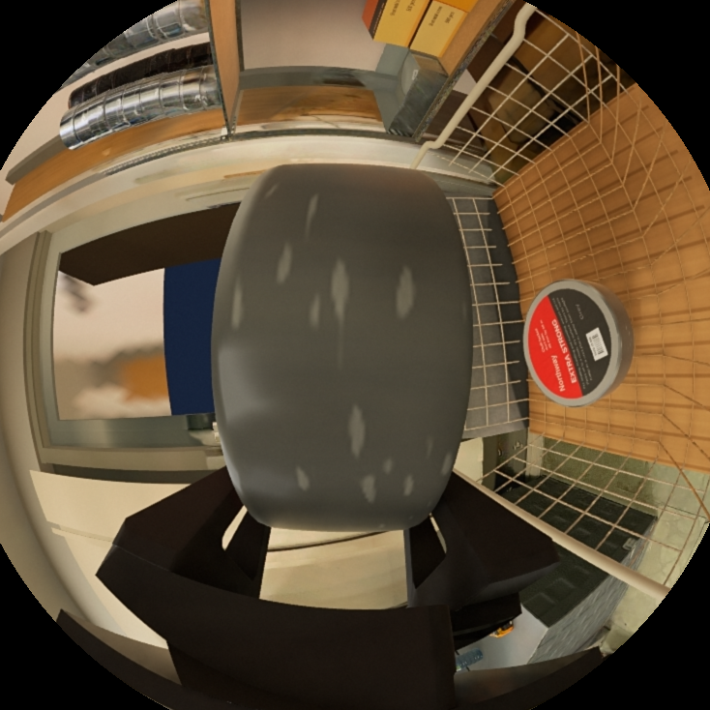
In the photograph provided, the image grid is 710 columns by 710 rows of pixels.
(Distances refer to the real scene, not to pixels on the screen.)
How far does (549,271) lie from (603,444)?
0.924ft

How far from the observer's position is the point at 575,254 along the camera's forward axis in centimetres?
29.5

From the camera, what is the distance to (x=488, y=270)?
451 millimetres

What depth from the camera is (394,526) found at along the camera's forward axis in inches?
2.61

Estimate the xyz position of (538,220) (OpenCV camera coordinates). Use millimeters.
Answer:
(309, -227, 348)

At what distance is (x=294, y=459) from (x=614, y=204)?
44.4 cm

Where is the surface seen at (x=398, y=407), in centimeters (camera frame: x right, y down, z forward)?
(0.8, 0.9, 4.7)

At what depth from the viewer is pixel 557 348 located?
0.264m

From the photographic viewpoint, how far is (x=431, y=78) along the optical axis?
14.78 inches

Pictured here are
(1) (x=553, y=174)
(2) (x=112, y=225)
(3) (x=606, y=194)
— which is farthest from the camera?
(2) (x=112, y=225)

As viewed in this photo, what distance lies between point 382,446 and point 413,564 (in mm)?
64

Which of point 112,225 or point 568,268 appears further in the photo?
point 112,225

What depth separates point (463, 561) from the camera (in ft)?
0.139

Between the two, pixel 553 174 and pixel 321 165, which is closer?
pixel 321 165

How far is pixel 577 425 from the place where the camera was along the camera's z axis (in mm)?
319

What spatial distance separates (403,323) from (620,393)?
1.338 feet

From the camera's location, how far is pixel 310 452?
0.158ft
